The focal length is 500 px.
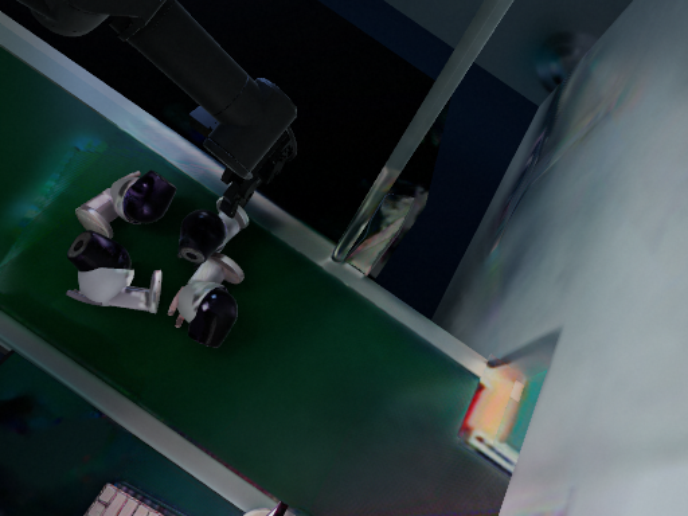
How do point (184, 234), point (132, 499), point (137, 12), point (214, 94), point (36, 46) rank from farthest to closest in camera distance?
point (36, 46)
point (184, 234)
point (132, 499)
point (214, 94)
point (137, 12)

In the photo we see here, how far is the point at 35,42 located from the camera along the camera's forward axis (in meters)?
1.122

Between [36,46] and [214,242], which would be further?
[36,46]

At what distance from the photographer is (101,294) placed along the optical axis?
2.790 feet

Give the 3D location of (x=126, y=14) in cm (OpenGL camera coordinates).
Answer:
(-22.6, 25.4, -52.4)

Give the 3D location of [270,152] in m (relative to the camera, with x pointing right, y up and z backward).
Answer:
(-0.112, 0.161, -0.768)

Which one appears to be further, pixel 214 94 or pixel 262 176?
pixel 262 176

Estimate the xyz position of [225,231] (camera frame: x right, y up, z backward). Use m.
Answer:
(-0.226, 0.050, -0.954)

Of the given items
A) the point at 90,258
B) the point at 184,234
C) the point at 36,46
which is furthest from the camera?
the point at 36,46

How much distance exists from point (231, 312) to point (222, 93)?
397 millimetres

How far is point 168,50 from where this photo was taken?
0.595m

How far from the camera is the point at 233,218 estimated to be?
3.356 ft

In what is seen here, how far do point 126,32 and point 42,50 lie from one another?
2.348 feet

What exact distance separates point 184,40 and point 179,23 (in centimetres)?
1.9

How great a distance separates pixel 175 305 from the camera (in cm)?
89.2

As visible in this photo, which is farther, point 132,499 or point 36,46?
point 36,46

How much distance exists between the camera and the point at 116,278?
0.855m

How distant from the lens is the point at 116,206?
3.077ft

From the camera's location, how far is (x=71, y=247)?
850 mm

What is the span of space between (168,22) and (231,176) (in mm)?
321

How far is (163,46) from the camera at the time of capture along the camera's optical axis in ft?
1.939

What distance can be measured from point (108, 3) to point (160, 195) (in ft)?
1.517

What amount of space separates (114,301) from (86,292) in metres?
0.047
